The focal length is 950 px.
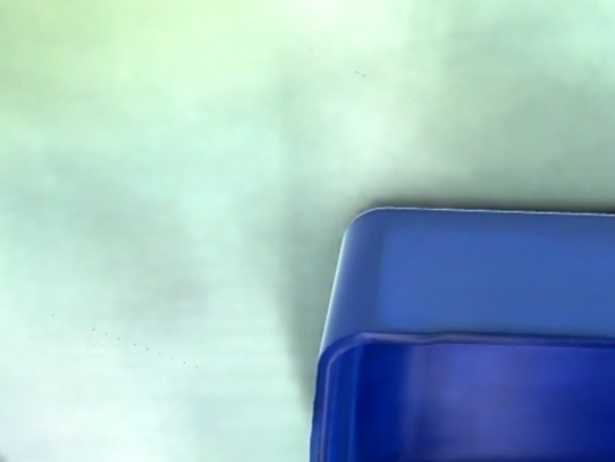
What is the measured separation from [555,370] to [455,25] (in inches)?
2.78

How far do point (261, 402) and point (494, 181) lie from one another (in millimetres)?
66

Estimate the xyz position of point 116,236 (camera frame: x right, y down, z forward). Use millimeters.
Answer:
(-32, 1, 161)

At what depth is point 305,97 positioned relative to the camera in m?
0.14

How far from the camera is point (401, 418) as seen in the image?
184mm

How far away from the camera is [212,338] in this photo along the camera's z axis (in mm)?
175

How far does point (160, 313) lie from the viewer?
0.563 ft

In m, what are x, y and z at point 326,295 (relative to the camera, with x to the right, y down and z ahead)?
(0.003, 0.011, 0.169)

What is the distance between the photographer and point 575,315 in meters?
0.13

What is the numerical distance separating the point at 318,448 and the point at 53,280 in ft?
0.19

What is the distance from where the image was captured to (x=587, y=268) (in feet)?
0.45

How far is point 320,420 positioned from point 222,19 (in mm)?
59

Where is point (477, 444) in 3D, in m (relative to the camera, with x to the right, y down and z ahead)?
(0.034, 0.042, 0.188)

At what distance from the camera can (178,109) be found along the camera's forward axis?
0.479 feet

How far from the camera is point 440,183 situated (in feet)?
0.50

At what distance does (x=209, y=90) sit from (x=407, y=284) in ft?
0.14

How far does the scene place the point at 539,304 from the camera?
0.431 feet
